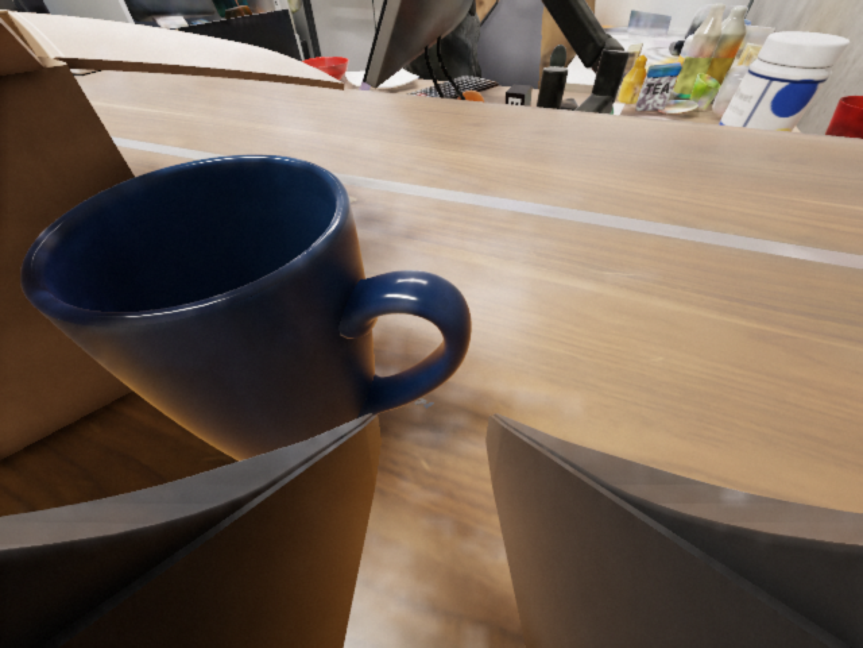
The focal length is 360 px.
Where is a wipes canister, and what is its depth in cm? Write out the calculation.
Location: (793, 87)
Endpoints: (752, 63), (813, 100)
Size in the image = √((813 − 752)² + (100 − 63)²) = 71 px
Physical size ≈ 11.1 cm
Distance from the camera = focal length × physical size / size in the image = 360 × 11.1 / 71 = 56.3 cm
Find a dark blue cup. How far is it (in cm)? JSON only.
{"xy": [255, 257], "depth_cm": 15.7}
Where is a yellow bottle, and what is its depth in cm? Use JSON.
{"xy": [633, 95], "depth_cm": 96.6}
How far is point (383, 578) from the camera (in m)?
0.13
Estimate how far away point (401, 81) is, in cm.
116.3
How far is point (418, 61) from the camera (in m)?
1.34
